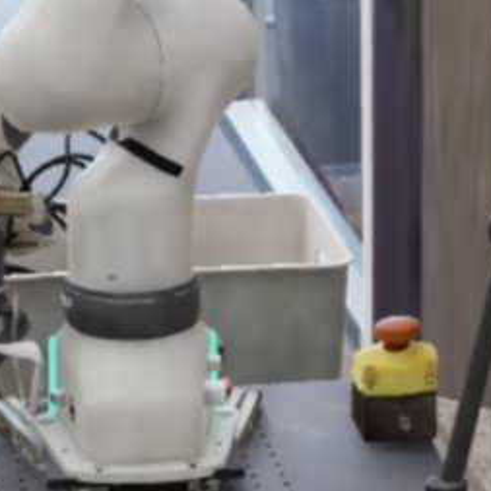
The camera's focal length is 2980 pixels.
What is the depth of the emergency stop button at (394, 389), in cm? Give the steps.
Physical size ≈ 11.4 cm
Edges: (394, 316), (394, 440)
Size in the image = 440 − 316 = 124 px
Distance from the camera = focal length × physical size ÷ size in the image = 2980 × 11.4 ÷ 124 = 274.0 cm
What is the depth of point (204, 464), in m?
2.56
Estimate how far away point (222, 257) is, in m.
3.26
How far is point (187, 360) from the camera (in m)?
2.59
